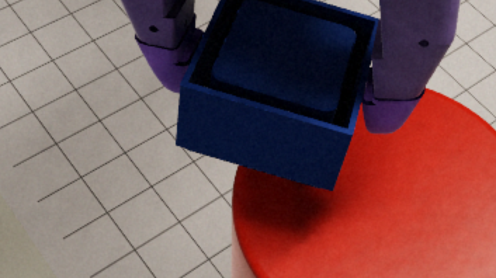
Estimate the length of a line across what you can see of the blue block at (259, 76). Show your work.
True size ≈ 3.1 cm
Edge pixels: (192, 57), (359, 106)
Apparent size = √((359 − 192)² + (106 − 57)²) = 174 px
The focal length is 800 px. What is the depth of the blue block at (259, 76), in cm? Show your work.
Distance = focal length × true size ÷ apparent size = 800 × 3.1 ÷ 174 = 14.3 cm
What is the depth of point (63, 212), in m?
0.268
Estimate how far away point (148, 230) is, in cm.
26.7
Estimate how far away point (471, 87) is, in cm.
31.5
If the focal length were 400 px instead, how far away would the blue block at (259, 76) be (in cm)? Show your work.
Distance = focal length × true size ÷ apparent size = 400 × 3.1 ÷ 174 = 7.1 cm
